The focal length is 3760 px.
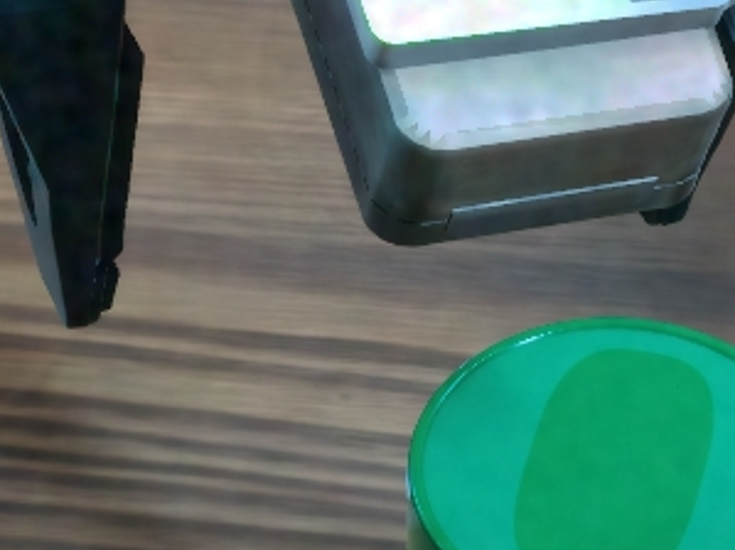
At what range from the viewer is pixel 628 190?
438mm

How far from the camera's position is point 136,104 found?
19.50 inches

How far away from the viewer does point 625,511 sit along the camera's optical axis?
0.592 meters

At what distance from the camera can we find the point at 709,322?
0.740 m

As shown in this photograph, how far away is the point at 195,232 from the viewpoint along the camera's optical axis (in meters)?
0.762

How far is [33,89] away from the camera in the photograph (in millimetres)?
483

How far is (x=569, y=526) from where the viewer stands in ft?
1.935

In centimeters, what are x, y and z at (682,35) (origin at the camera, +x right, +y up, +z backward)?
(3.6, 2.8, -43.1)

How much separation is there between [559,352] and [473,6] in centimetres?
20.0

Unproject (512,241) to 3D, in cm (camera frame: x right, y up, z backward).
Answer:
(2.9, 0.7, -75.8)

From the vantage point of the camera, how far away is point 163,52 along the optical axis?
2.631 ft

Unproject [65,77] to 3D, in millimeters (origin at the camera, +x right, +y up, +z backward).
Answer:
(-39, 25, -483)

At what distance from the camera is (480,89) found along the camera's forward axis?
42.3 cm

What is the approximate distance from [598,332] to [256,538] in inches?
4.32
